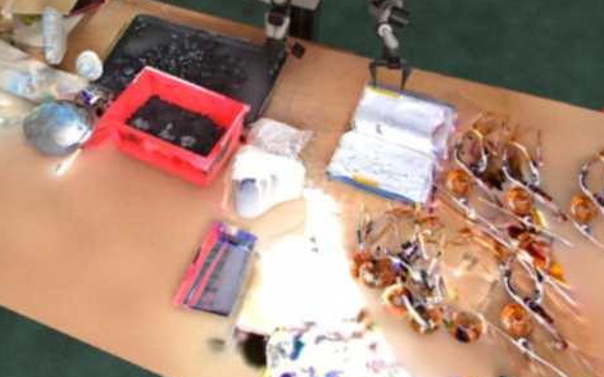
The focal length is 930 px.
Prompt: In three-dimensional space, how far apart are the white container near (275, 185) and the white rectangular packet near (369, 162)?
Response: 0.34 m.

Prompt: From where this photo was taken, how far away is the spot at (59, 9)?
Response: 3.34 m.

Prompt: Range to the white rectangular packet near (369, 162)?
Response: 3.04 m.

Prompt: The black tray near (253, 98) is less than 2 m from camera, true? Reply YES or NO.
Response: NO.

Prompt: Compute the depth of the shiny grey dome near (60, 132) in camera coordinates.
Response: 2.97 m.

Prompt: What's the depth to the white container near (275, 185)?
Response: 2.90 m.

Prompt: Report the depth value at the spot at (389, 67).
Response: 2.99 m.

